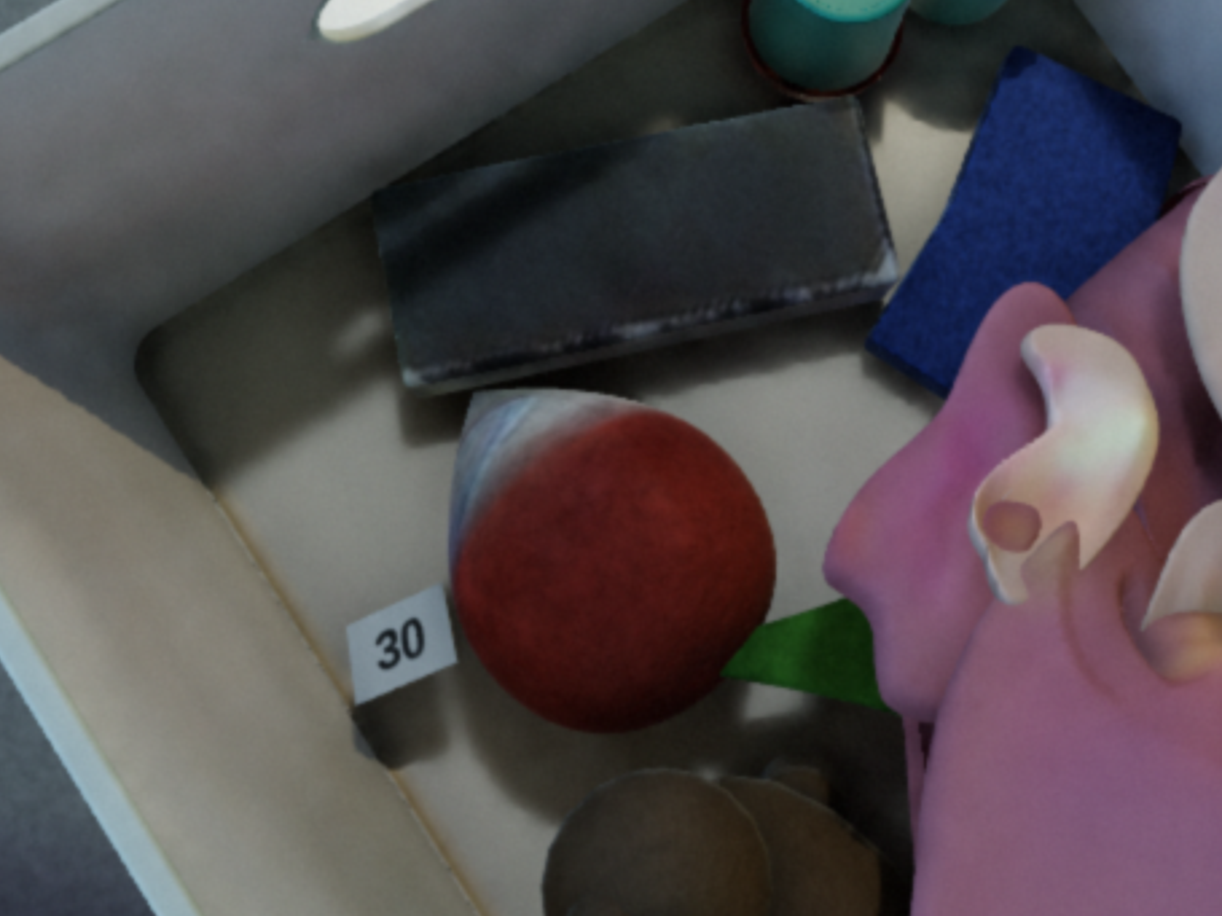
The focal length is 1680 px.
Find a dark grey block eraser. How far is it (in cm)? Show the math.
Location: (672, 253)
Edges: (387, 296), (880, 193)
Size in the image = sqrt((880 - 387)^2 + (296 - 193)^2) = 504 px
True size: about 12.4 cm
Distance = focal length * true size / size in the image = 1680 * 12.4 / 504 = 41.3 cm
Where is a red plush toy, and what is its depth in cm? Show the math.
Location: (605, 552)
Edges: (672, 413), (672, 717)
Size in the image = 717 - 413 = 304 px
True size: about 6.8 cm
Distance = focal length * true size / size in the image = 1680 * 6.8 / 304 = 37.6 cm
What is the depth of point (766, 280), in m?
0.415
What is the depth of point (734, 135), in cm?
42.2
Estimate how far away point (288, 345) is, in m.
0.428
